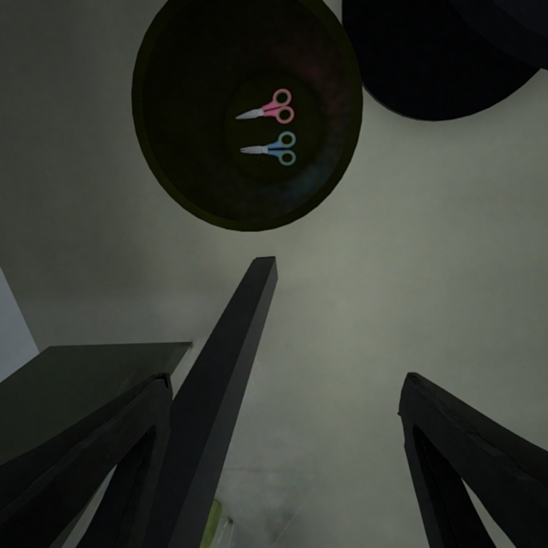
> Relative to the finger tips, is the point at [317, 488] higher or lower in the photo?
lower
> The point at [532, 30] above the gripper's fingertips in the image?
yes
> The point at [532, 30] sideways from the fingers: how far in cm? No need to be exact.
18 to the right
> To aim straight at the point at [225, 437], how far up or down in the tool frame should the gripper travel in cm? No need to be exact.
23 down
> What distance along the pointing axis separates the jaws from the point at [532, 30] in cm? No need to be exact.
22
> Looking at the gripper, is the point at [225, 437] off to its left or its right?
left
